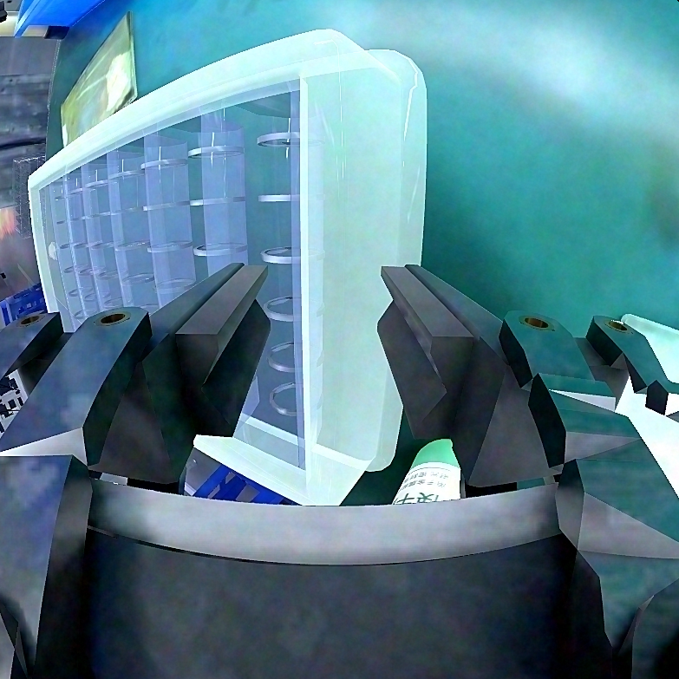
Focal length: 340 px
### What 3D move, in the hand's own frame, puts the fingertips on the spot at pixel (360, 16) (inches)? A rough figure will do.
I'd say 1 in to the right, 5 in up and 2 in forward.

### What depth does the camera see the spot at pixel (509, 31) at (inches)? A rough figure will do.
About 3 in from the camera.

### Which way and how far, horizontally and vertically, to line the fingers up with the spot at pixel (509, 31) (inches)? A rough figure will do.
The move is 3 in to the right and 4 in up.

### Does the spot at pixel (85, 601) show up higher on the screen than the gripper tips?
No.

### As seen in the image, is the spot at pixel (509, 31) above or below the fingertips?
In the image, the spot at pixel (509, 31) is above the fingertips.

